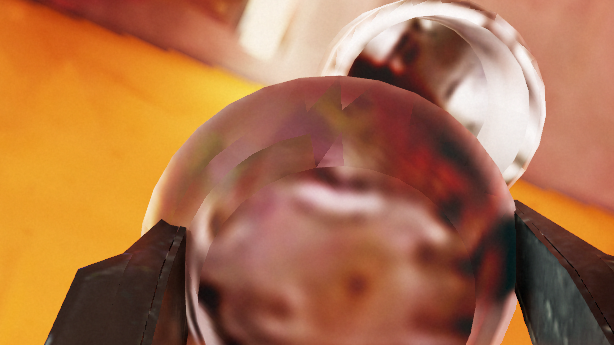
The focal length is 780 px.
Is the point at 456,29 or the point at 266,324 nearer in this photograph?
the point at 266,324

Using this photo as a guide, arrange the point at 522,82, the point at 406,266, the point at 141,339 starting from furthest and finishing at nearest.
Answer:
the point at 522,82
the point at 406,266
the point at 141,339

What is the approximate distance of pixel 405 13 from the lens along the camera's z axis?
176 mm

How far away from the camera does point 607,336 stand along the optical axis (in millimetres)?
92

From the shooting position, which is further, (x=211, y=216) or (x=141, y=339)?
(x=211, y=216)

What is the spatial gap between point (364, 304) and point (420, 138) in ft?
0.089

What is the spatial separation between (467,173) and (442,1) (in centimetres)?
6.8

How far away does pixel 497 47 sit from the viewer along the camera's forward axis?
0.614 feet

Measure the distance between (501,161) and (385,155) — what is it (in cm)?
8.3

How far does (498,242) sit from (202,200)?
1.83 inches

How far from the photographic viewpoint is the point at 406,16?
6.94 inches

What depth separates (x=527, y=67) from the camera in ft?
0.587

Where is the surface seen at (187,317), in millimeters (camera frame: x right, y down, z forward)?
(-18, 22, 119)

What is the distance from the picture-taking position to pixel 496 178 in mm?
127

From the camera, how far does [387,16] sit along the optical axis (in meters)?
0.176

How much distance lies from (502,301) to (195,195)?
5.1 centimetres

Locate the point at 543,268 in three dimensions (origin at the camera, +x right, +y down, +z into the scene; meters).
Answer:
(0.035, 0.014, 0.115)

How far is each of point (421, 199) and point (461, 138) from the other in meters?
0.019

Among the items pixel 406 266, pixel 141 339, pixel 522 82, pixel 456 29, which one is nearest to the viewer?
pixel 141 339

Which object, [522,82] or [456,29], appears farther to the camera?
[456,29]

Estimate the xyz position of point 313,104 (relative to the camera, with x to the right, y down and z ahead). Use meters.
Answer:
(0.001, -0.011, 0.120)

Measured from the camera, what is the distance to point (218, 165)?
0.119m

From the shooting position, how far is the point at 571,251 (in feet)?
0.366
